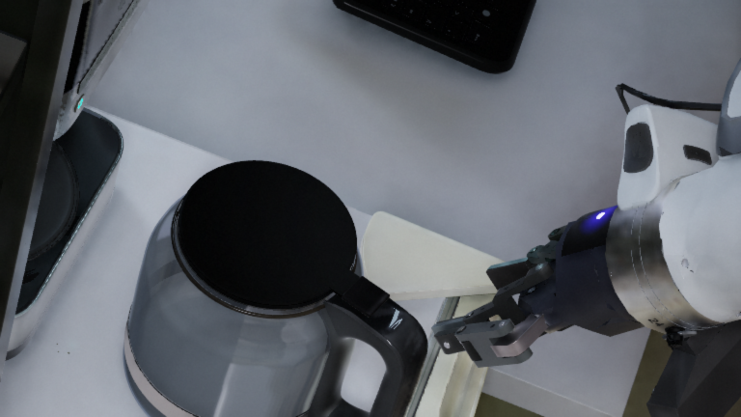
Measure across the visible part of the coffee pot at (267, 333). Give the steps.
Physical span ≈ 16.3 cm
Opposite edges: (135, 288), (379, 288)
Span in pixels = 379 − 135 = 244 px
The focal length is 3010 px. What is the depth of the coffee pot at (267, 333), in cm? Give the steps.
Depth = focal length × physical span ÷ span in pixels = 3010 × 16.3 ÷ 244 = 201.1 cm
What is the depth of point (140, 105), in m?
2.362
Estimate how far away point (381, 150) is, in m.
2.387
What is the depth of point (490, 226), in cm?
236.1
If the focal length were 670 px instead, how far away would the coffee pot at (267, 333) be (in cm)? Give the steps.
Depth = focal length × physical span ÷ span in pixels = 670 × 16.3 ÷ 244 = 44.8 cm
